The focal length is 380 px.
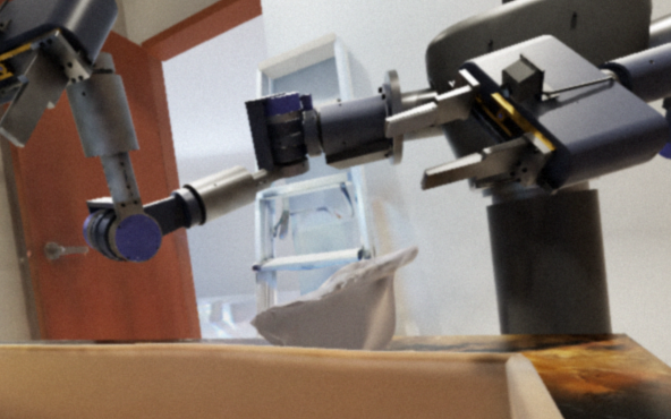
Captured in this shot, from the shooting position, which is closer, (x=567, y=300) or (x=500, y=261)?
(x=567, y=300)

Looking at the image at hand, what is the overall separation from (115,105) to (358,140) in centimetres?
44.5

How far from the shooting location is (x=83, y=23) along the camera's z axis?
311mm

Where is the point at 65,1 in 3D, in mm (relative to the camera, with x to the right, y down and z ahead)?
(-226, -169, 309)

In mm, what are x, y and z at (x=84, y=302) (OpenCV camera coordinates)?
(-927, 343, 1228)

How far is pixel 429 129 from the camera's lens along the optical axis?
0.79 meters

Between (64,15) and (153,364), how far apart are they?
341mm

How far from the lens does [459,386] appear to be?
6.3cm

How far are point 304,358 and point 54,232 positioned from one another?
148.2cm

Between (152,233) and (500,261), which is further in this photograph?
(500,261)

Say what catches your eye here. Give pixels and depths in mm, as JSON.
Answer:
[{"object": "crumpled wrapping", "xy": [314, 321], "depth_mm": 252}, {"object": "metal ladder", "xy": [263, 284], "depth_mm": 1208}]

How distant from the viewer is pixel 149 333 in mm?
1487

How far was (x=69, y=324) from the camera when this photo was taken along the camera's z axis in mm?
1153

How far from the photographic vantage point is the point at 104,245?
0.51 m

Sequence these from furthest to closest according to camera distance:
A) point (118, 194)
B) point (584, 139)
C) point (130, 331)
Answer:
point (130, 331) > point (118, 194) > point (584, 139)

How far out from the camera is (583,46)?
0.66 metres

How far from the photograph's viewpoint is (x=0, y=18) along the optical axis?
32.9 cm

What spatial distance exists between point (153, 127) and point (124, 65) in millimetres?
281
